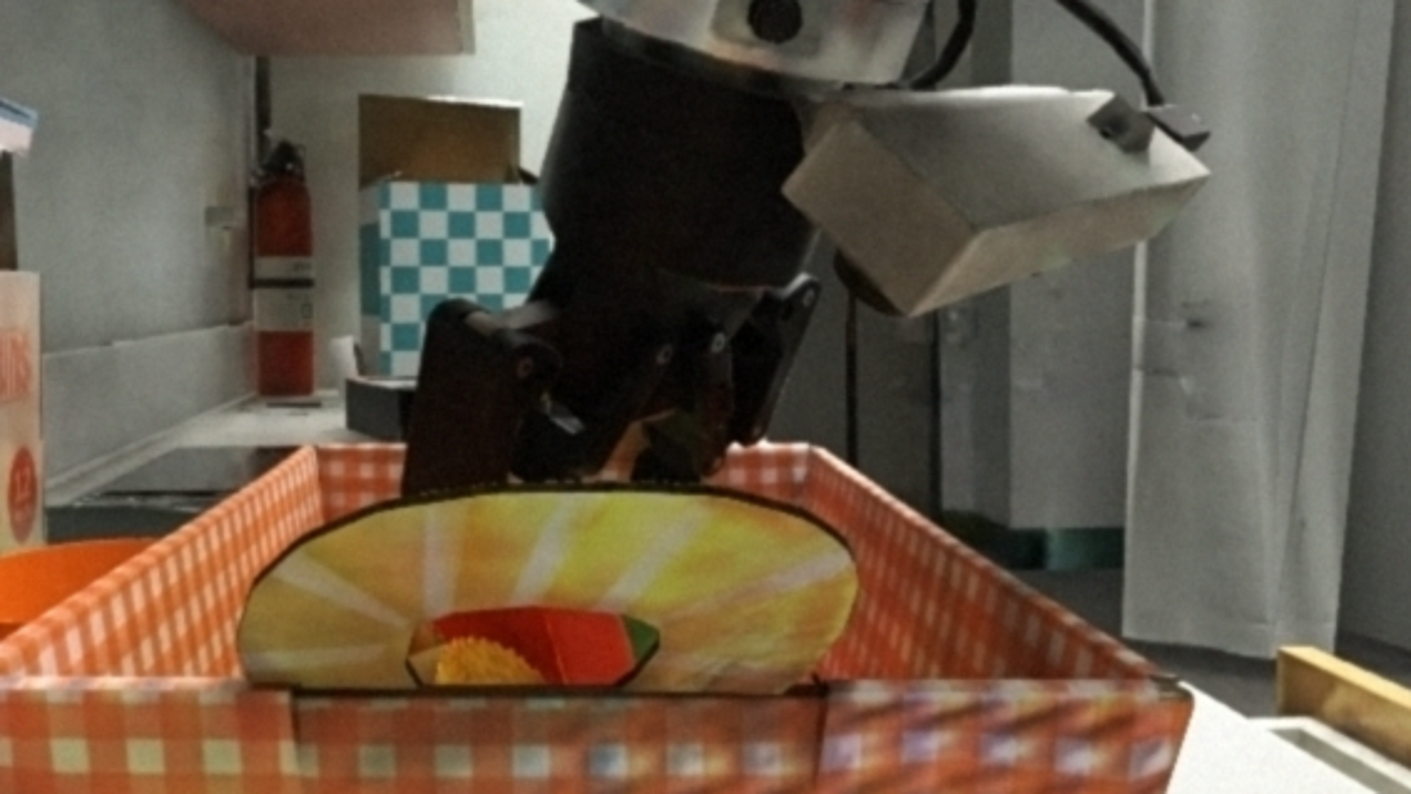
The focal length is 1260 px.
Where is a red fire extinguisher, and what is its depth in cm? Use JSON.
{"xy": [284, 294], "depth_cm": 175.9}
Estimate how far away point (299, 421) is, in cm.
143.7
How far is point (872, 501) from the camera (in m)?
0.332
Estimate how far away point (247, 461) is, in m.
1.059
